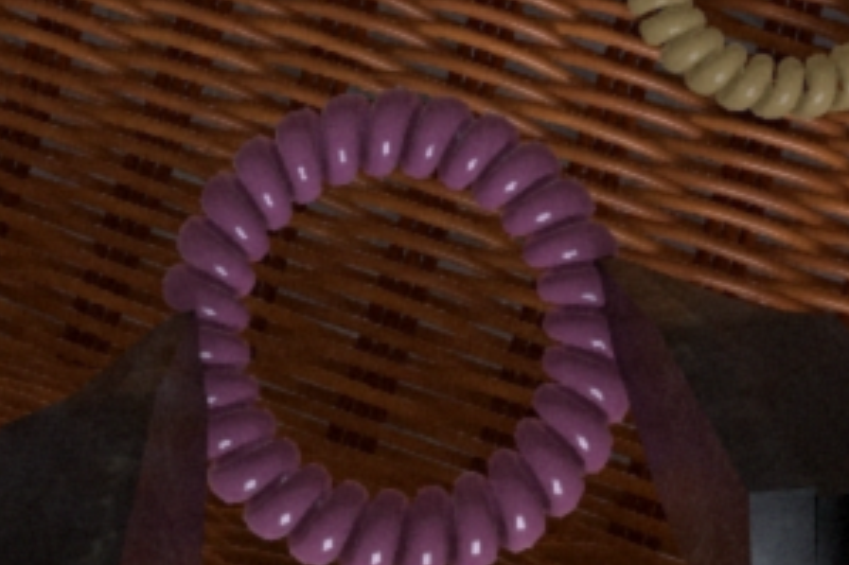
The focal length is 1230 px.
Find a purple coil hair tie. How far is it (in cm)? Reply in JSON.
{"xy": [265, 174], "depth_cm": 13.7}
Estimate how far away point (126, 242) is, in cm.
21.0
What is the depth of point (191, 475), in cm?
11.5
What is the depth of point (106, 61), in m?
0.216
